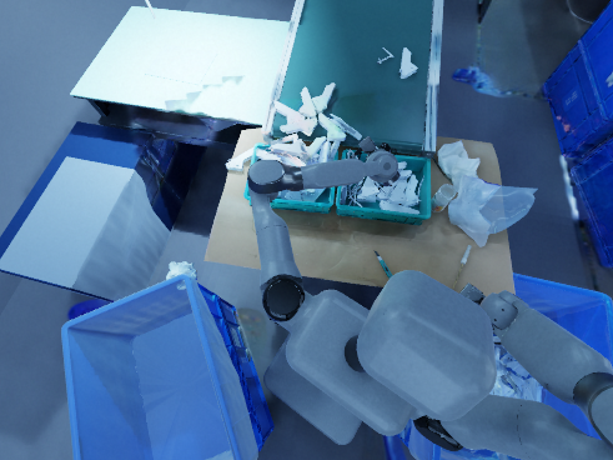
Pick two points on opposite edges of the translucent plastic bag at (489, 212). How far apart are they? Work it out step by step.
True span ~ 22.9 cm
Edge pixels: (483, 245), (495, 183)
Span in pixels = sqrt((495 - 483)**2 + (245 - 183)**2) = 63 px
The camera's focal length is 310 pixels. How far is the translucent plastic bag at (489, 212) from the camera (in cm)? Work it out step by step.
Distance from the camera = focal length * true span / span in pixels = 310 * 22.9 / 63 = 112.7 cm
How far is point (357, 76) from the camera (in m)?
1.334
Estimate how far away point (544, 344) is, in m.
0.541
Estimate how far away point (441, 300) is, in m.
0.398
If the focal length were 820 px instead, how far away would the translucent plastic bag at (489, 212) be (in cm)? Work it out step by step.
Distance from the camera = focal length * true span / span in pixels = 820 * 22.9 / 63 = 298.1 cm
